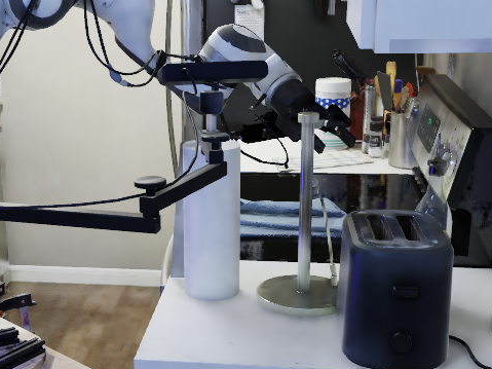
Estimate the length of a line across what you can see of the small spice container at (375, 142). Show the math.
Real span ~ 12.5 cm
Edges: (375, 158), (377, 116)
Span in pixels = sqrt((377 - 375)**2 + (158 - 116)**2) = 42 px
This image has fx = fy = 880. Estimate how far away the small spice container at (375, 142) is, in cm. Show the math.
Distance = focal length * real span / span in pixels = 880 * 12.5 / 42 = 261.9 cm
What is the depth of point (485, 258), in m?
1.740
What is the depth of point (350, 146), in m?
1.641
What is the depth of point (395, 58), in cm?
294.7
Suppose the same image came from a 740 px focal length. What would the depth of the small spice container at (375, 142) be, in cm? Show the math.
Distance = focal length * real span / span in pixels = 740 * 12.5 / 42 = 220.2 cm
